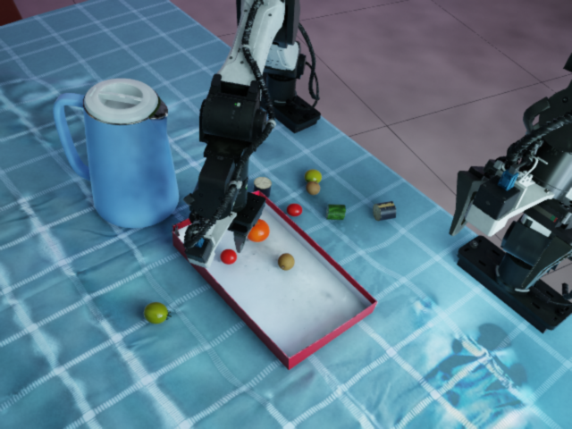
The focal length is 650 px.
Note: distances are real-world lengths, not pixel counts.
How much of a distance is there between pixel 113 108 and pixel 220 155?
23.6cm

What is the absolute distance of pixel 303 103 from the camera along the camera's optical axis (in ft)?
4.549

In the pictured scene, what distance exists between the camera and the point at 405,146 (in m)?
2.338

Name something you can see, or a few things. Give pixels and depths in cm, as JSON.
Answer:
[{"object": "light blue pitcher", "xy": [121, 116], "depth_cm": 98.8}, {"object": "green tomato", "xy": [157, 310], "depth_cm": 97.4}]

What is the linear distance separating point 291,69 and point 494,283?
1.813 feet

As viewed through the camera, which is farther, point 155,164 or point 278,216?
point 278,216

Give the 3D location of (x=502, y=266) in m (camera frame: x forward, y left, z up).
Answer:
(1.061, -0.355, -0.086)

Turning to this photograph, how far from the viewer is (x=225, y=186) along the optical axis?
83.9 cm

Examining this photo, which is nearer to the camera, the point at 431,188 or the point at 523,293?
the point at 523,293

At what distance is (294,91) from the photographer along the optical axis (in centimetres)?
137.8

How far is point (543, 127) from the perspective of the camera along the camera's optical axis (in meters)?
0.520

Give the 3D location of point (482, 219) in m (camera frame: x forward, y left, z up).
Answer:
(0.619, -0.187, -0.005)

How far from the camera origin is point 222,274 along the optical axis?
3.511 ft

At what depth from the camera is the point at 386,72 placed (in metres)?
2.674

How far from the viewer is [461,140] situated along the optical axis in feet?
7.842

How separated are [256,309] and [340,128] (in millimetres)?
1452

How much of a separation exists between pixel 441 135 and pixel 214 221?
1.755 meters

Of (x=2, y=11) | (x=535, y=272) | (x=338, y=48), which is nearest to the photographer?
(x=535, y=272)
